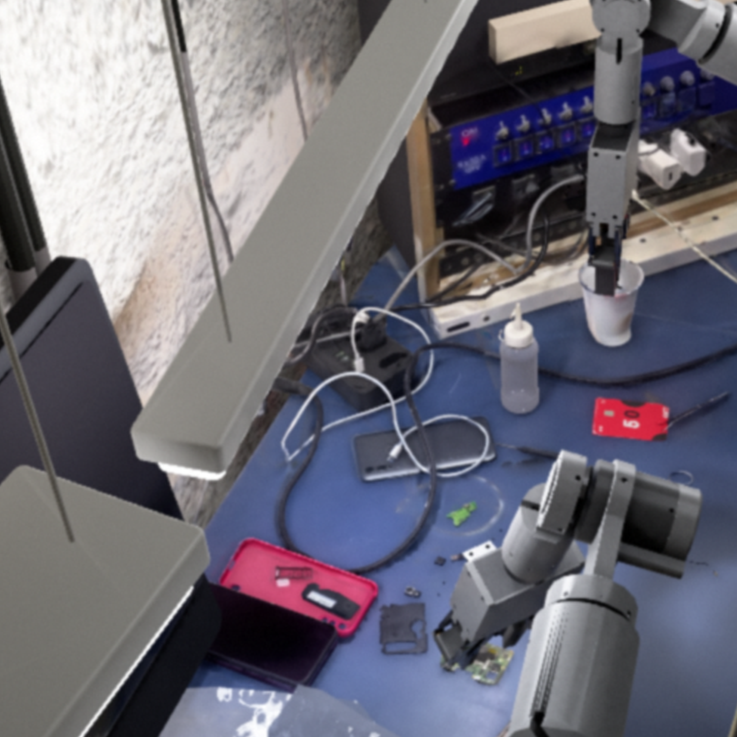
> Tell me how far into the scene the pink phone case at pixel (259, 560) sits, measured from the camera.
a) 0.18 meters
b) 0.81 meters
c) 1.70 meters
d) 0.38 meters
c
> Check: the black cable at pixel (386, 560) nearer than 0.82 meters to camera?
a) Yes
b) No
b
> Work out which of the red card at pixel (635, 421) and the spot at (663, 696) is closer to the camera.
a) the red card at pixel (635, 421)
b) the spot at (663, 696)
b
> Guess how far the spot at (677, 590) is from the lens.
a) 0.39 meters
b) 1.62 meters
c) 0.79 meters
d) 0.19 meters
b
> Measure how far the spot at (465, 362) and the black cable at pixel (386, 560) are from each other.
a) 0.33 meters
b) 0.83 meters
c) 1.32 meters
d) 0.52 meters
a
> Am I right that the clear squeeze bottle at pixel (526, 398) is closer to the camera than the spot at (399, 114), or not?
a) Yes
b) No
b
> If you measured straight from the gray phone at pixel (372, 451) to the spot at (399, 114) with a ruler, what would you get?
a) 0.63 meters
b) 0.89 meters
a
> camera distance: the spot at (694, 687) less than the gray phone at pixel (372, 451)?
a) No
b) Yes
b
